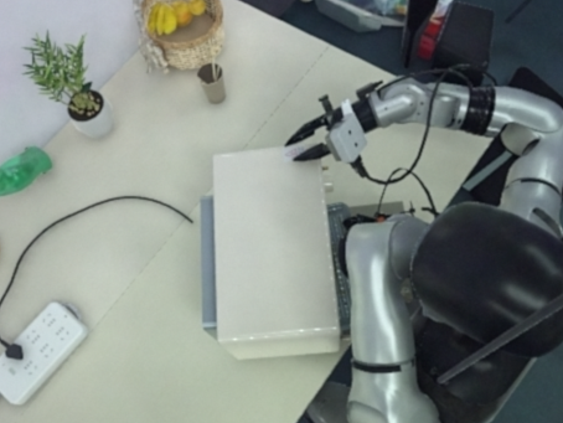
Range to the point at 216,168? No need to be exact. roughly 32 inches
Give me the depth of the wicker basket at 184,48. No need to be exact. roughly 41 inches
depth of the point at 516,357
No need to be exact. roughly 21 inches
